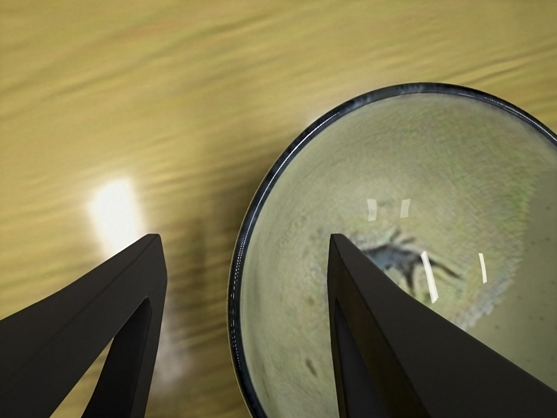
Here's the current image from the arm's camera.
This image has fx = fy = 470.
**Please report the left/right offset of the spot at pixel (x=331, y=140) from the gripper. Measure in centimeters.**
right by 2.3 cm

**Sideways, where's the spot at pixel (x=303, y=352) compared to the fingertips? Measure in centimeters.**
right by 1.6 cm

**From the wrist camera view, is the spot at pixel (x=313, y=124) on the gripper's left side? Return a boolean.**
false

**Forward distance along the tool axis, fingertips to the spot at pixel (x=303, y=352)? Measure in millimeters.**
18 mm

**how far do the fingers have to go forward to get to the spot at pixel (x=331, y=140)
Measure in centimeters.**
4.1 cm

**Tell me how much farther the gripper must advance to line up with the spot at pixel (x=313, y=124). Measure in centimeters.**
2.7 cm

